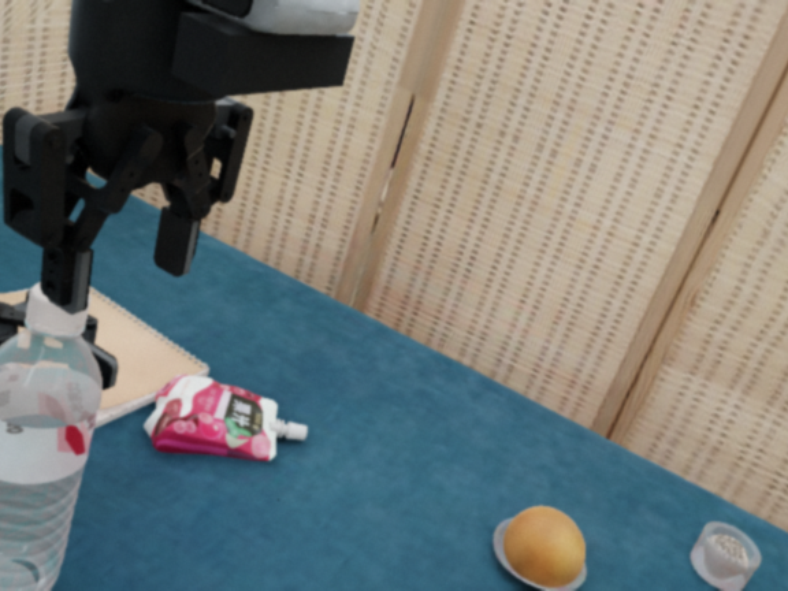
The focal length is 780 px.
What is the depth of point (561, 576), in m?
0.673
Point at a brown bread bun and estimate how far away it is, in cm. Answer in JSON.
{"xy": [546, 549], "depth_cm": 67.2}
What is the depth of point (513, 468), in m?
0.828
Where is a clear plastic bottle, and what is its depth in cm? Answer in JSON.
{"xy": [32, 498], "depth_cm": 47.1}
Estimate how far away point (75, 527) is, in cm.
58.9
